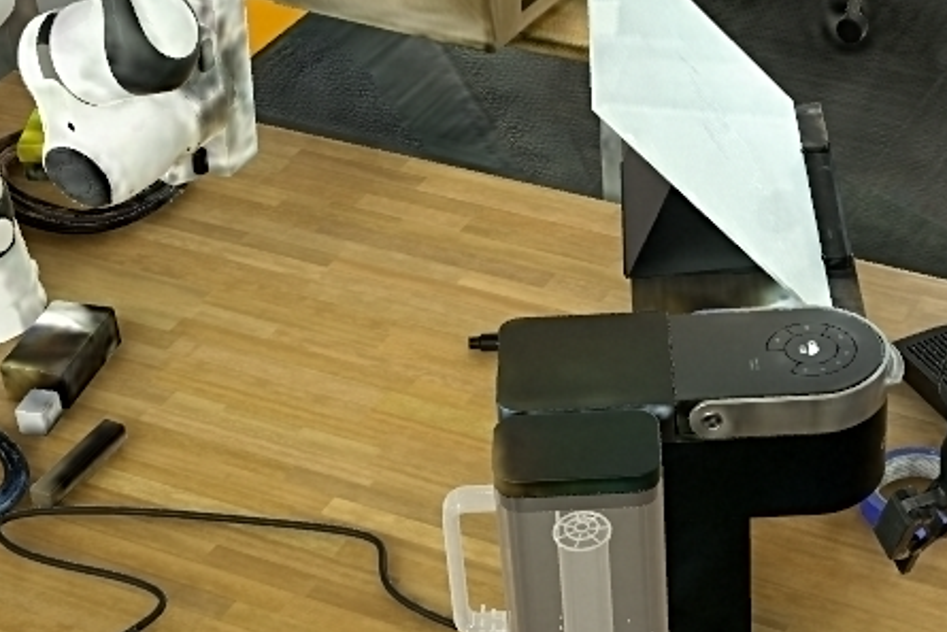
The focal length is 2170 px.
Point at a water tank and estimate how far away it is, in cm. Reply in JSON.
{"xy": [613, 626], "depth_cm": 159.8}
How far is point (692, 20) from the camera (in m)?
2.042
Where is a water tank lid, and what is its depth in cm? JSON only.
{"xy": [622, 462], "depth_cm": 152.7}
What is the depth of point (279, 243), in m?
2.351
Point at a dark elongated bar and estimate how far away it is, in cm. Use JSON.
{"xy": [94, 441], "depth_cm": 204.7}
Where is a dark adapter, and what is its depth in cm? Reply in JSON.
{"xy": [64, 339], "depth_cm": 214.1}
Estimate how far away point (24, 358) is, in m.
2.118
